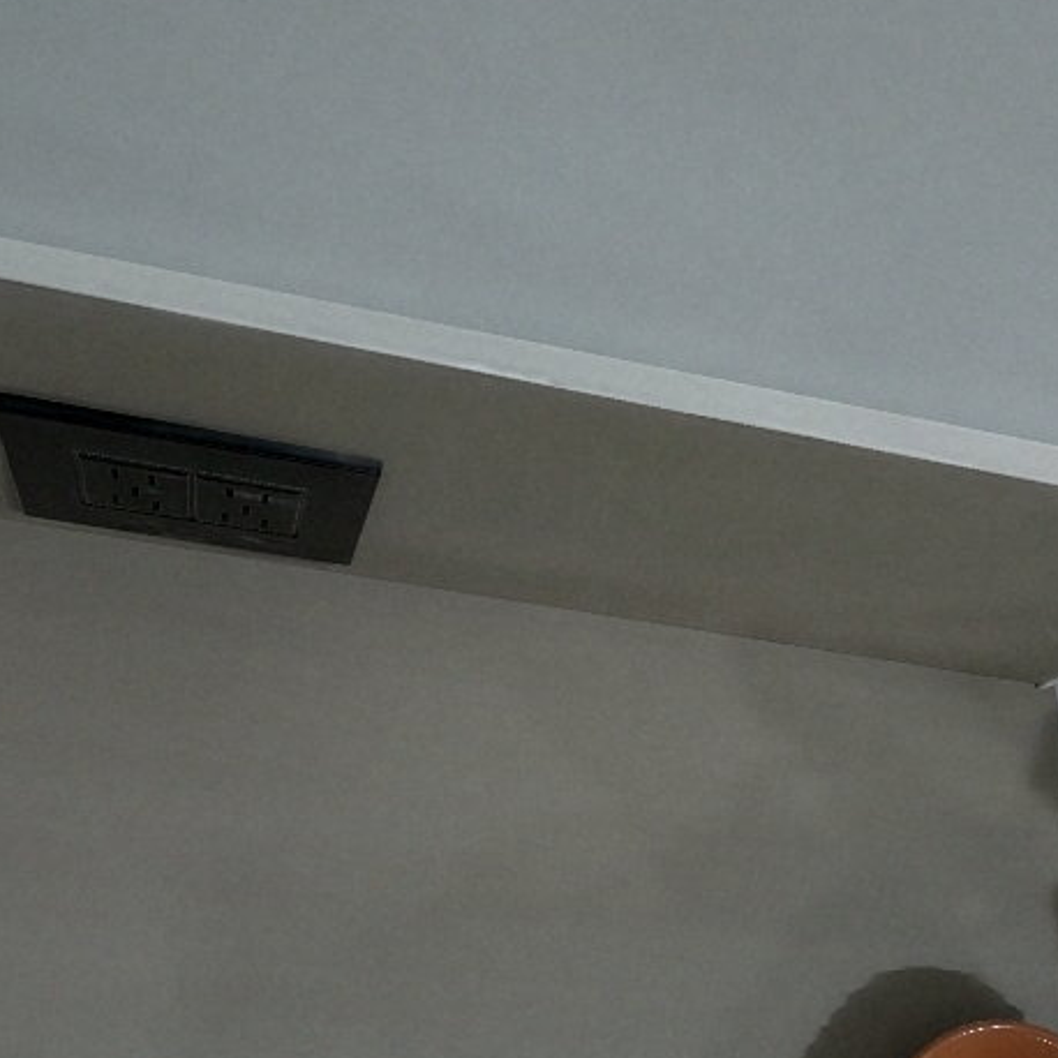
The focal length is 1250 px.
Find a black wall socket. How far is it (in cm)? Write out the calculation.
Position in the image: (343, 490)
Endpoints: (4, 452), (366, 516)
Size in pixels = √((366 - 4)² + (516 - 452)²) = 368 px
Physical size ≈ 12.1 cm
Depth = focal length × physical size / size in pixels = 1250 × 12.1 / 368 = 41.1 cm
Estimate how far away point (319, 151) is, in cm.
29.2
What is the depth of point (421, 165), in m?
0.29
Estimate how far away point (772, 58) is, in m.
0.26
